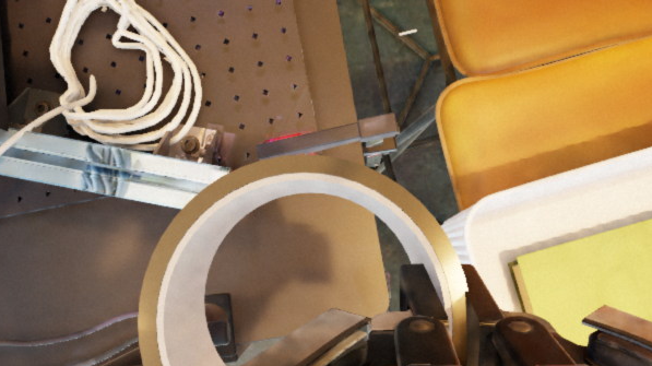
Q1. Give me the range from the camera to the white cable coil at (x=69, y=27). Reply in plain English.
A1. Measured from the camera, the white cable coil is 46.8 cm away.

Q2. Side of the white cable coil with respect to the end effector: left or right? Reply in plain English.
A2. From the hand's current position, the white cable coil is to the left.

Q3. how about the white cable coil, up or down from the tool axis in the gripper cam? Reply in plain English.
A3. In the gripper's camera frame, the direction toward the white cable coil is up.

